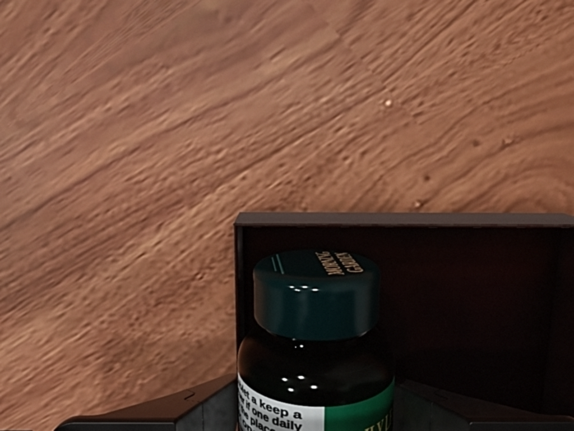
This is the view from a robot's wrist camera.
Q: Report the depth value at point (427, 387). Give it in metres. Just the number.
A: 0.152
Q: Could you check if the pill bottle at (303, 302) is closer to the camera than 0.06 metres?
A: No
